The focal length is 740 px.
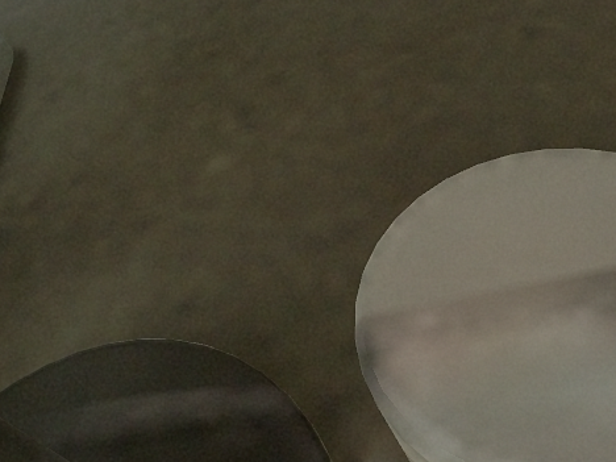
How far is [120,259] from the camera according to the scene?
1.265ft

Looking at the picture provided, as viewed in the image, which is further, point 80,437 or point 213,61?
point 213,61

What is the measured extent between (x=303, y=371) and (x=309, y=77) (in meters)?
0.195

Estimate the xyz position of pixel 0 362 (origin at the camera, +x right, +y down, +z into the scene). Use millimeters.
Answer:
(-151, 65, 364)

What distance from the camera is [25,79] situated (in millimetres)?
523

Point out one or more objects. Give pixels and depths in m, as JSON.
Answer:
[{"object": "pale tapered cylinder", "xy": [567, 423], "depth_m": 0.167}]

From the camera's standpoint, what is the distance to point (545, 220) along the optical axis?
0.205 metres

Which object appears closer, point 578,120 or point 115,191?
point 578,120

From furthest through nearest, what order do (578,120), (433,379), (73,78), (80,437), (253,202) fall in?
(73,78) → (253,202) → (578,120) → (80,437) → (433,379)

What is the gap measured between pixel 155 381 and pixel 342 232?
0.114m

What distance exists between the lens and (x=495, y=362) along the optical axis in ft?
0.597

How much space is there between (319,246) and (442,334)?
167 mm

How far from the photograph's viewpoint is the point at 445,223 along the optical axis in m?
0.214

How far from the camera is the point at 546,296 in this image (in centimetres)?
18.9

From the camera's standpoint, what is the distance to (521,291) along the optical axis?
193mm

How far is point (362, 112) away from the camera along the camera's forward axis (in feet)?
1.330

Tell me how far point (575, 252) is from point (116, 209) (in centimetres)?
27.9

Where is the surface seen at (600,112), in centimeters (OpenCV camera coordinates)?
(14.2, -5.7, 35.8)
